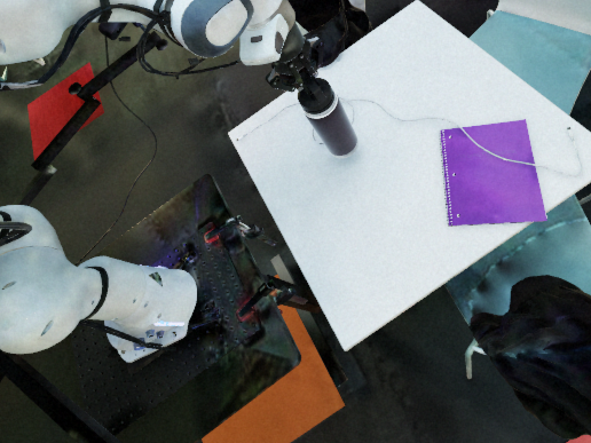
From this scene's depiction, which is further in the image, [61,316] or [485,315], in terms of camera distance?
[485,315]

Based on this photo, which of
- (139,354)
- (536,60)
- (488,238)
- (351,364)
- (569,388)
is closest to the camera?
(569,388)

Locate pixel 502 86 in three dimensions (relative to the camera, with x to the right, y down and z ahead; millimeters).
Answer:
(547, -357, 895)

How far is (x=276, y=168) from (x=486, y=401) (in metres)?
1.106

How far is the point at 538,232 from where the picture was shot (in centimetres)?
99.4

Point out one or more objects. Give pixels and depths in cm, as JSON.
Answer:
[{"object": "purple notebook", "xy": [499, 189], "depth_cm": 81.6}, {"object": "black jacket", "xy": [561, 386], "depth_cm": 55.5}, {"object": "dark purple water bottle", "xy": [336, 141], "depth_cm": 88.2}]

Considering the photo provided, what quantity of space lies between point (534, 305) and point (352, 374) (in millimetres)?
972

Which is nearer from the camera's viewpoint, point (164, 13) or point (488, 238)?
point (164, 13)

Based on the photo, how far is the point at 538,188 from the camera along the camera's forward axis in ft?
2.569

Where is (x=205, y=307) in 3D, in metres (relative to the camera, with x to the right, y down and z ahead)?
(-0.199, 0.188, 0.897)

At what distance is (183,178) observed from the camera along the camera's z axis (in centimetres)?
222.7

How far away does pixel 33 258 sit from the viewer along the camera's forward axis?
1.908ft

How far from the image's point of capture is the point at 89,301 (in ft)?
2.084

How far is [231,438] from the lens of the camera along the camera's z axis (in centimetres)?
165.4

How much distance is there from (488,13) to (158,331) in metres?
1.547

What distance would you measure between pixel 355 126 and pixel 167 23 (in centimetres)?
64.2

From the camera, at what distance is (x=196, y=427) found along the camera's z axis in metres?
0.840

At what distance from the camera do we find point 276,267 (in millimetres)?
1735
